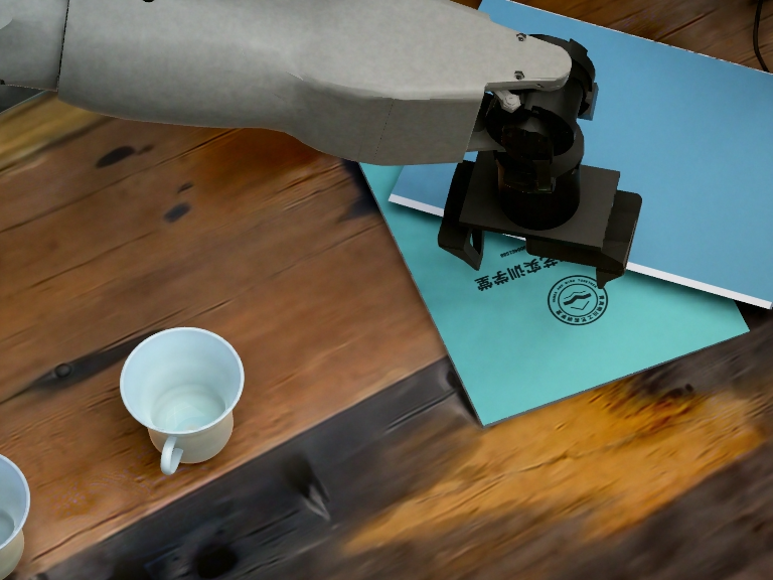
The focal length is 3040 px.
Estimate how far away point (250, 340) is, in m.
2.249
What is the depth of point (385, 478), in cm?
218.2
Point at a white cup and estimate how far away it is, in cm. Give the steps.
Position in the image: (175, 411)
Edge pixels: (155, 333), (220, 449)
Size in the image = √((220 − 155)² + (449 − 333)²) = 133 px
Actual size ≈ 9.7 cm
Distance = focal length × actual size / size in the image = 3040 × 9.7 / 133 = 221.7 cm
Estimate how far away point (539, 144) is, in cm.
201.5
